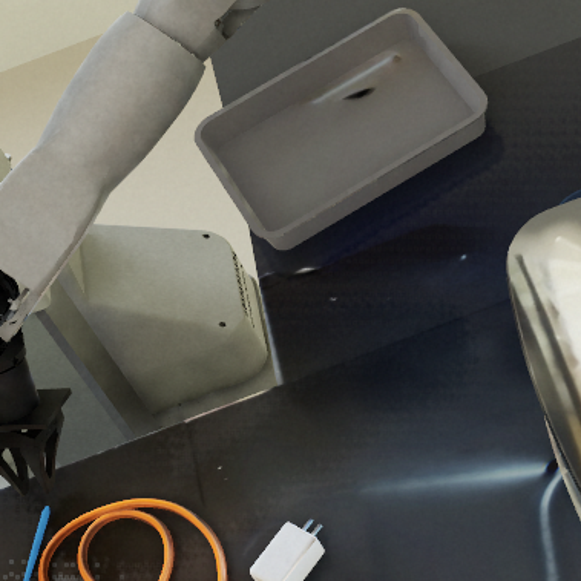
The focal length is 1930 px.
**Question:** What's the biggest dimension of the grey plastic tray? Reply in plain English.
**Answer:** About 30 cm, I think.

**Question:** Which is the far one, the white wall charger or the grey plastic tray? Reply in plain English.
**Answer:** the grey plastic tray

